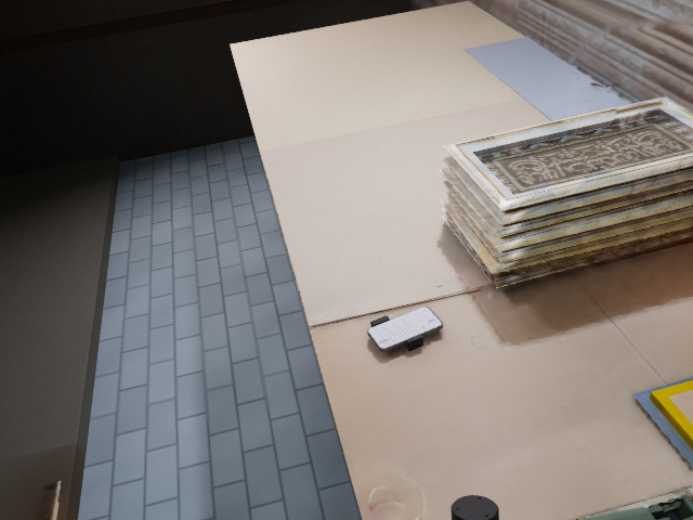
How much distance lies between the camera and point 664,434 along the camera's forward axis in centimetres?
98.6

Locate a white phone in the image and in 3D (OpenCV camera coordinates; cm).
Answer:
(405, 324), at (11.1, 12.1, 121.4)

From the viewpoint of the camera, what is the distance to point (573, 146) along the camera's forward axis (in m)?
1.347

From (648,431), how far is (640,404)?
0.054m

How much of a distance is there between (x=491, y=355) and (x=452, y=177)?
0.405m

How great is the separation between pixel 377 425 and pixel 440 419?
0.103 meters

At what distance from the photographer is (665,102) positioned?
1.422 metres

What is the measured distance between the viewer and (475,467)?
976 mm

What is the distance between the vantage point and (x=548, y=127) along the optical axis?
1385 millimetres

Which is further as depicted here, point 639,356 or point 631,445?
point 639,356

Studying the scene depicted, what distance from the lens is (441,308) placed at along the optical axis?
1.273m

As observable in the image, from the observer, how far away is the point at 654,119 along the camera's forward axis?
4.606 ft

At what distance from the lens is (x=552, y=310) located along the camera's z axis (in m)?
1.233

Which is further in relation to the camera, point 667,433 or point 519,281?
point 519,281

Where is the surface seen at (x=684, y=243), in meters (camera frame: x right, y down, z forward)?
(0.708, -0.035, 1.353)

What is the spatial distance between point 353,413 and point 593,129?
0.810 m

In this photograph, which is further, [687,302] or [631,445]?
[687,302]

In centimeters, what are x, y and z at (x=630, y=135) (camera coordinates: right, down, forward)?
(59.7, -26.0, 135.8)
